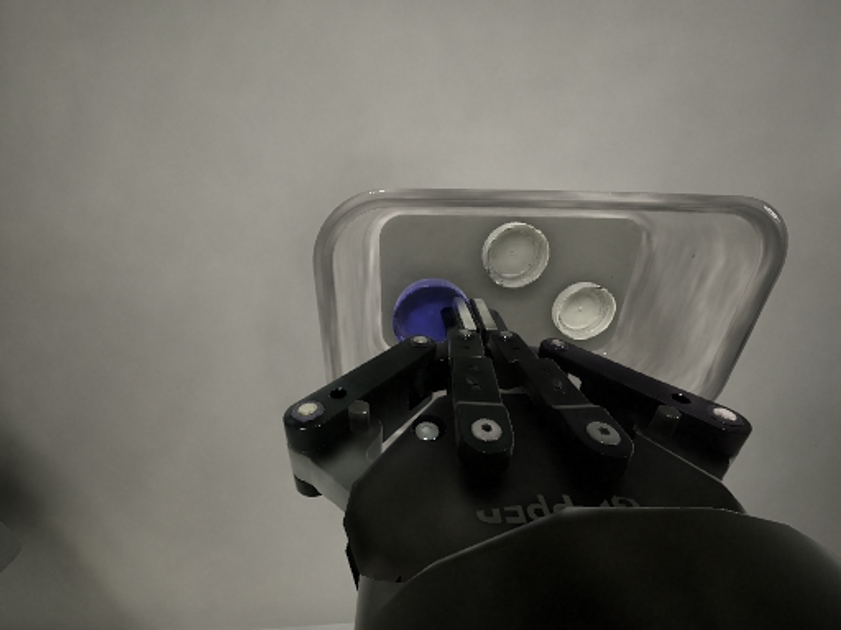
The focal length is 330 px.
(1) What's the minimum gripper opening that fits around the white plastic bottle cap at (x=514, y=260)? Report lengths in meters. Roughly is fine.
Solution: 0.03 m
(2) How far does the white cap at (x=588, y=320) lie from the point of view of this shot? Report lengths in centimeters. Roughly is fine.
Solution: 19 cm
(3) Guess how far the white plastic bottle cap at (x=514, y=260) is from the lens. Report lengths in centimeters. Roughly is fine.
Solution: 17 cm
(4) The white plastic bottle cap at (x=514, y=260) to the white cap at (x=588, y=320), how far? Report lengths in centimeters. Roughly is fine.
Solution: 6 cm
